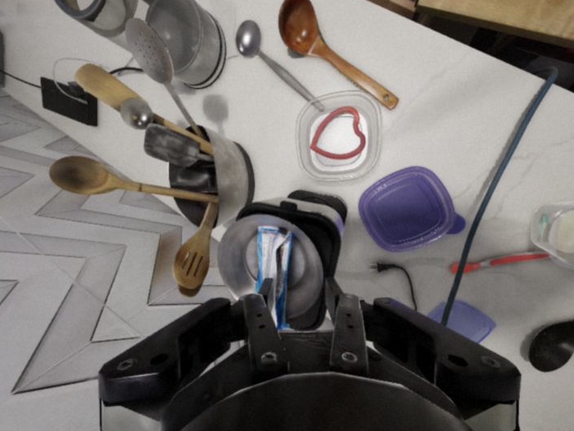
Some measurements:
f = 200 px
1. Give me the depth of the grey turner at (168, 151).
388 mm.
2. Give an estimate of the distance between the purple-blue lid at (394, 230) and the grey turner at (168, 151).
494 mm.
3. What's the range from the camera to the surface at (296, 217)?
239 mm.
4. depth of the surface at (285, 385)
31 mm.
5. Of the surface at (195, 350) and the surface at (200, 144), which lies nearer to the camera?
The surface at (195, 350).
